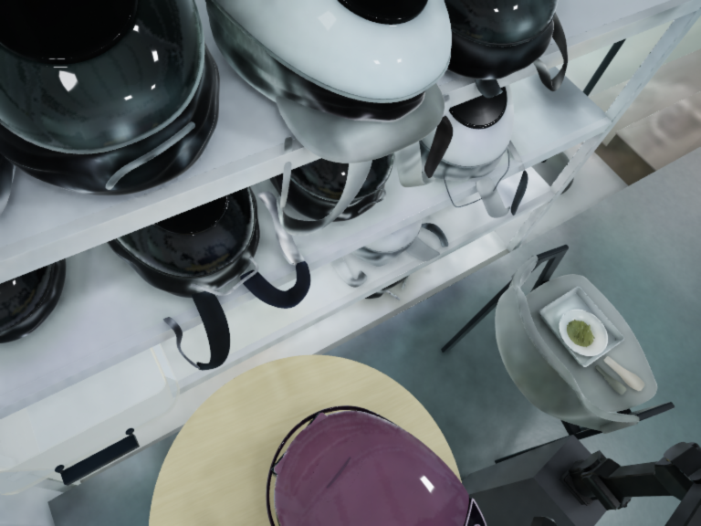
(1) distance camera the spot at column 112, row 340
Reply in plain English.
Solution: Its depth is about 1059 millimetres.
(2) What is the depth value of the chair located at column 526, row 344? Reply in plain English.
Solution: Depth: 1163 millimetres.
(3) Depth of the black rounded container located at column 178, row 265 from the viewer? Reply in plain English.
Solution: Maybe 1027 millimetres.
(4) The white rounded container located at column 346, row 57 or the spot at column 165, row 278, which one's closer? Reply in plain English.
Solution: That would be the white rounded container located at column 346, row 57.
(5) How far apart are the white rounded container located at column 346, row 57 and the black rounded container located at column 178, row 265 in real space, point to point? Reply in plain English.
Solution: Approximately 567 millimetres.
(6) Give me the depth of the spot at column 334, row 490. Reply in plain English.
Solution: About 752 millimetres from the camera.
